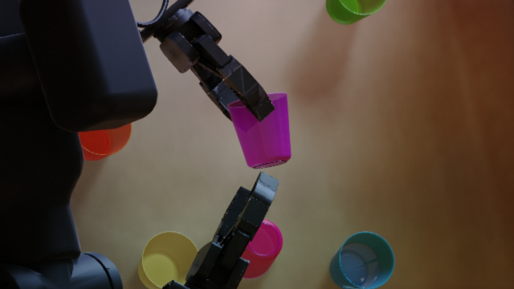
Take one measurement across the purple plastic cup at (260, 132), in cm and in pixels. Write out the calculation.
Real size ≈ 6.6 cm
Edge pixels: (237, 137), (289, 126)
Size in pixels = √((289 − 237)² + (137 − 126)²) = 53 px
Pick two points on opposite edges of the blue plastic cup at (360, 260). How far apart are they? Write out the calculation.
Real size ≈ 9.0 cm
Edge pixels: (330, 260), (394, 260)
Size in pixels = 394 − 330 = 64 px
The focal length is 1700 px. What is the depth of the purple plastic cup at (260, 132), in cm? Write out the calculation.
Depth = focal length × real size / size in pixels = 1700 × 6.6 / 53 = 211.7 cm
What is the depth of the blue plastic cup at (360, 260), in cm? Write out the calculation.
Depth = focal length × real size / size in pixels = 1700 × 9.0 / 64 = 239.1 cm
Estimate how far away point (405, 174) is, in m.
2.410
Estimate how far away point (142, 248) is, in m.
2.287
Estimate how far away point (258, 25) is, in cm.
240.6
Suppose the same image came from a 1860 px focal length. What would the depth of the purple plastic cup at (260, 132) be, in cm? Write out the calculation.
Depth = focal length × real size / size in pixels = 1860 × 6.6 / 53 = 231.6 cm
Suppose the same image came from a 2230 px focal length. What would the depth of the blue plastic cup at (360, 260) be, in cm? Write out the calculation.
Depth = focal length × real size / size in pixels = 2230 × 9.0 / 64 = 313.6 cm
